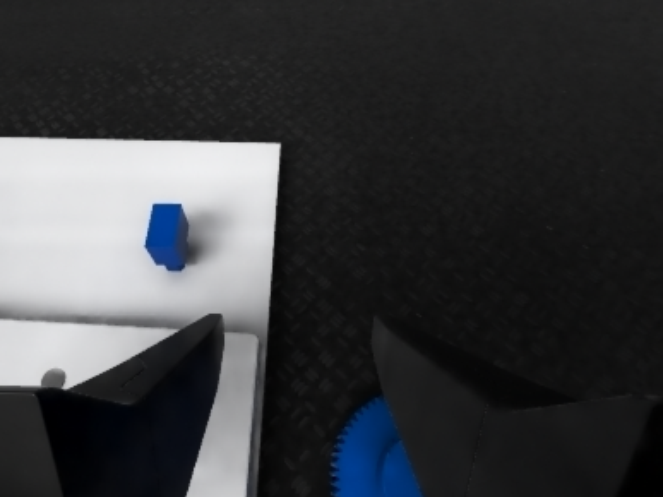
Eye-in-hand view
the surface at 466,180 z distance from camera: 21.8 centimetres
farther from viewpoint the surface at 650,403 vs the surface at 519,79: The surface at 519,79
range to the surface at 276,101: 23.5 centimetres
larger camera distance the surface at 555,227 or the surface at 465,398: The surface at 555,227
the surface at 617,38 range from camera: 29.0 centimetres
estimated 3D distance, the surface at 466,180 to the surface at 555,227: 4.6 centimetres
Euclidean distance the surface at 465,398 to the surface at 276,101: 21.1 centimetres
